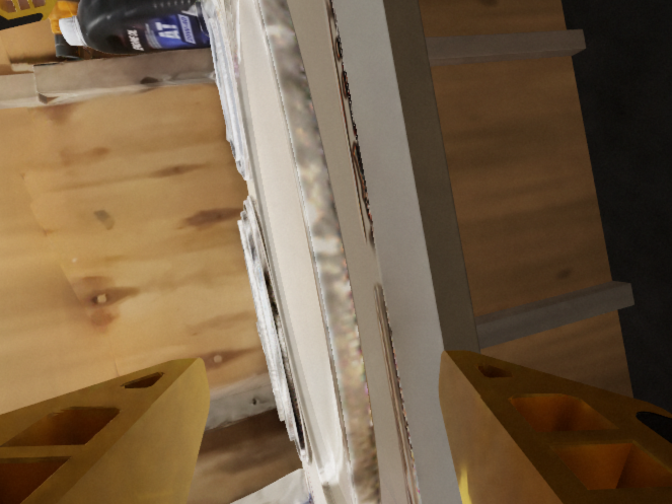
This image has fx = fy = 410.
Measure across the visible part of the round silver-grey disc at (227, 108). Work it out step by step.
Physical span ≈ 19.8 cm
Opposite edges: (210, 18), (238, 159)
Apparent span = √((238 − 210)² + (159 − 18)²) = 144 px
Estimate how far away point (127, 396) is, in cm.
6.8
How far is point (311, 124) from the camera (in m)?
0.07
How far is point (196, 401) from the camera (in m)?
0.08
